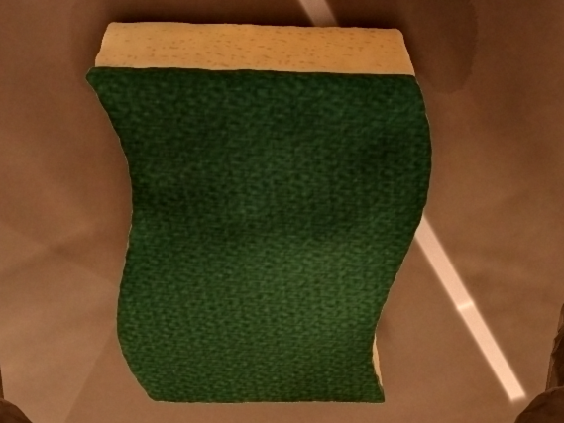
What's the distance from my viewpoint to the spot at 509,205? Approx. 210 millimeters.
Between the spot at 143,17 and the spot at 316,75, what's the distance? Approx. 47 millimeters.
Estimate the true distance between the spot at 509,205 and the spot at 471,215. Approx. 11 millimeters.
